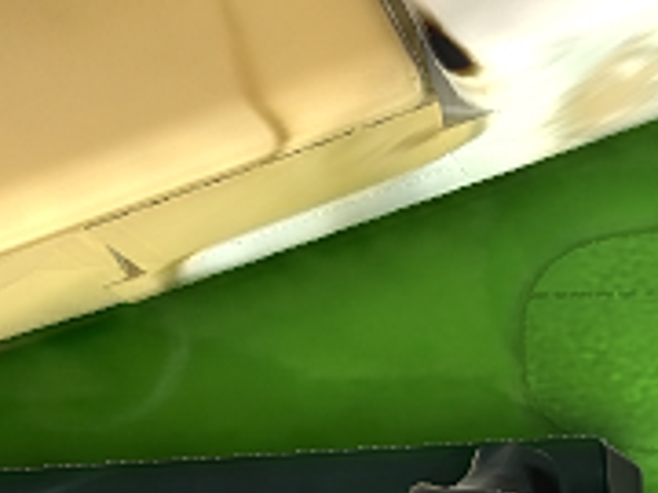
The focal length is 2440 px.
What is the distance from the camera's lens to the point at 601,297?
0.526 metres

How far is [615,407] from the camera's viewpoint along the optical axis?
0.521 m

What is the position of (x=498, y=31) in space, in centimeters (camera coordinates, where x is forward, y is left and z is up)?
(45.5, -3.1, 4.0)

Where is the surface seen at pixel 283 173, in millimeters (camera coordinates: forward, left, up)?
(483, 9, 14)

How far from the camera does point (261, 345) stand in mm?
541

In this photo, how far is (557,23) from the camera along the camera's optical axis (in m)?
0.454

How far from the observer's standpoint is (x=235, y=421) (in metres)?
0.539

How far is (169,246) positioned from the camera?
1.666 ft

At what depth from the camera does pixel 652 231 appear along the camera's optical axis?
0.527 m

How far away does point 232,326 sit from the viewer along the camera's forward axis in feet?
1.783

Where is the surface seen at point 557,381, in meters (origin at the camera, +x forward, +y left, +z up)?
(0.525, -0.049, -0.029)

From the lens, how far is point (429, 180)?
0.518m
